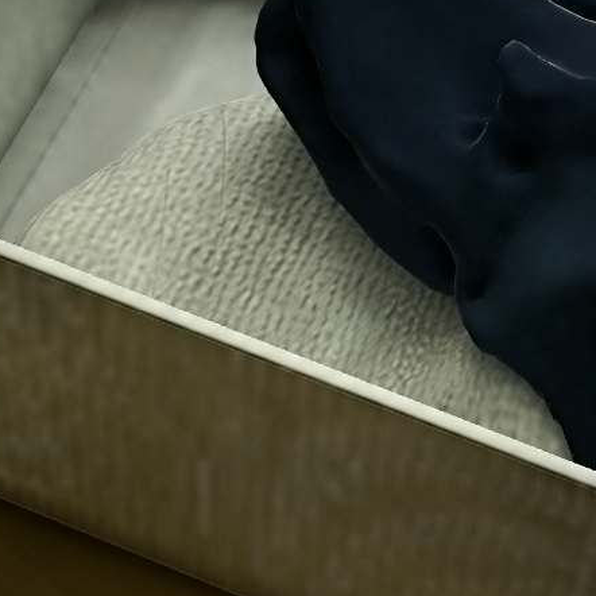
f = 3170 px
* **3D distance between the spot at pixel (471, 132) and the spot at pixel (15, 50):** 0.178 m
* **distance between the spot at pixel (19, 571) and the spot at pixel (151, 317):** 0.166 m
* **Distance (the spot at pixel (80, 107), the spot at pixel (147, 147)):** 0.050 m
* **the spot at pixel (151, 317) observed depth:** 0.877 m
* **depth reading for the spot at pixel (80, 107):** 1.107 m
